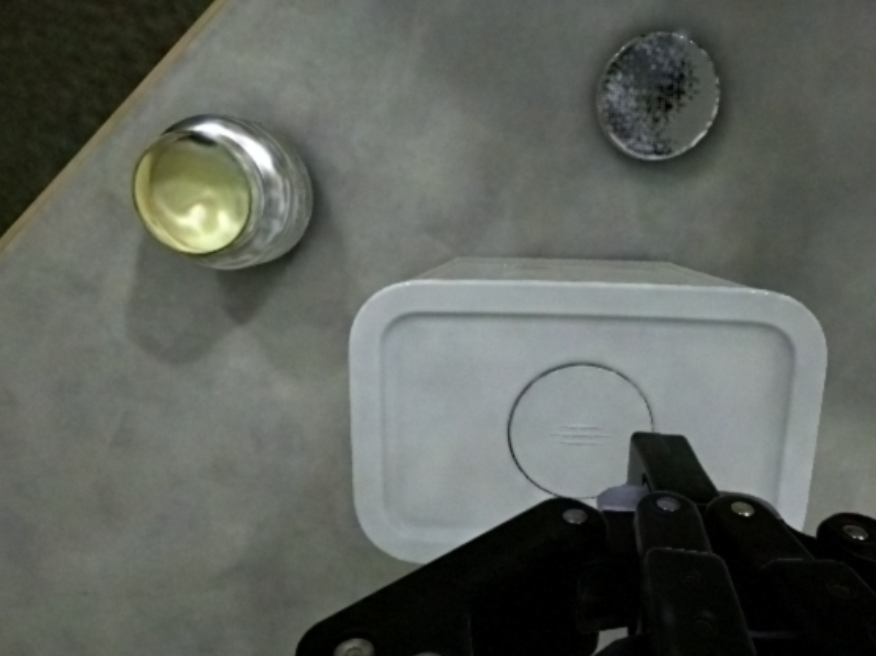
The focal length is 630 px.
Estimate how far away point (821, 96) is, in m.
0.342
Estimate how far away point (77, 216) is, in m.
0.372
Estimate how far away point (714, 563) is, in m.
0.093
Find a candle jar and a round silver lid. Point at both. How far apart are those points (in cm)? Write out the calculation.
Candle jar: pixel (202, 181), depth ≈ 31.9 cm
Round silver lid: pixel (642, 93), depth ≈ 33.3 cm
Gap in the image plane ≈ 23.0 cm
Depth gap = 33.3 − 31.9 = 1.4 cm
Straight-line distance = √(gap in the image plane² + depth gap²) = √(23.0² + 1.4²) = 23.0 cm
